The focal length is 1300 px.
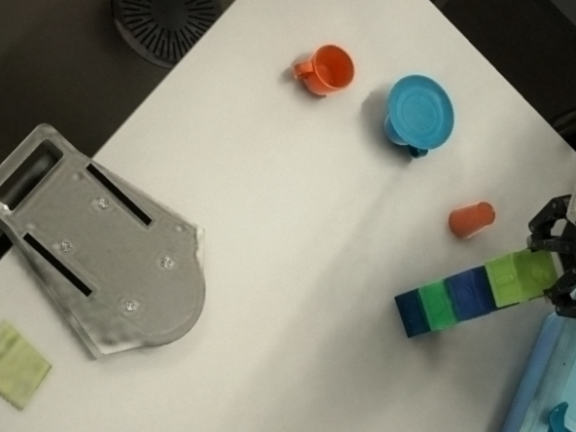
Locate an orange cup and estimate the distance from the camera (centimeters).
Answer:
[334, 65], 165.7 centimeters

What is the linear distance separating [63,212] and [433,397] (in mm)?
520

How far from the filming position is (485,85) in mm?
1784

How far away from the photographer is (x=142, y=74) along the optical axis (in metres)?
2.291

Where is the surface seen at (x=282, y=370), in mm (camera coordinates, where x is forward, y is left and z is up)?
(1528, 6, -181)

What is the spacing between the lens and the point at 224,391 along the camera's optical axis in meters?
1.485

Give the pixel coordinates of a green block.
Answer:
(526, 280)

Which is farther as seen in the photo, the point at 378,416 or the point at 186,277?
the point at 378,416

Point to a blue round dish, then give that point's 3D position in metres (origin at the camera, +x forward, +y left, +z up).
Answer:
(419, 98), at (1.666, -0.168, 0.150)

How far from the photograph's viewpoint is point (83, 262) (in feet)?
4.670

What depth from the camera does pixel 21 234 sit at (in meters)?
1.399

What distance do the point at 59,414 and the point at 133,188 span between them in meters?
0.268

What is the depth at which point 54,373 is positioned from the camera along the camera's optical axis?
4.584ft

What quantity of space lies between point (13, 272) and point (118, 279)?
11.5 centimetres

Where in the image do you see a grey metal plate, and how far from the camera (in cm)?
[128, 298], 143.8 cm

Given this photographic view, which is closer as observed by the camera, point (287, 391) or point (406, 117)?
point (287, 391)

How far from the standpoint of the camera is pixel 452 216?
1.690 m

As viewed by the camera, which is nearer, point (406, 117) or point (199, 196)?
point (199, 196)

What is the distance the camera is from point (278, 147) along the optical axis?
5.262 ft

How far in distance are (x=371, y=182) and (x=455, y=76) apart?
219 mm

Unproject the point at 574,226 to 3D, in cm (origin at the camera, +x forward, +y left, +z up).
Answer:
(138.4, -30.3, -1.1)
